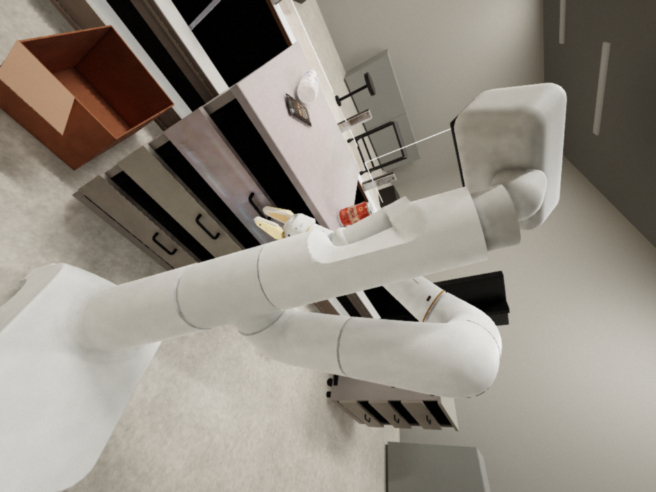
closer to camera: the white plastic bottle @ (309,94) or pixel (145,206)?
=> The white plastic bottle @ (309,94)
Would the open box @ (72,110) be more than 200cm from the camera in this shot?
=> No
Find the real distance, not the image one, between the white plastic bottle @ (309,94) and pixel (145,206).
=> 77.1cm
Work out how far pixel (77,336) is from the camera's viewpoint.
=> 69.3cm
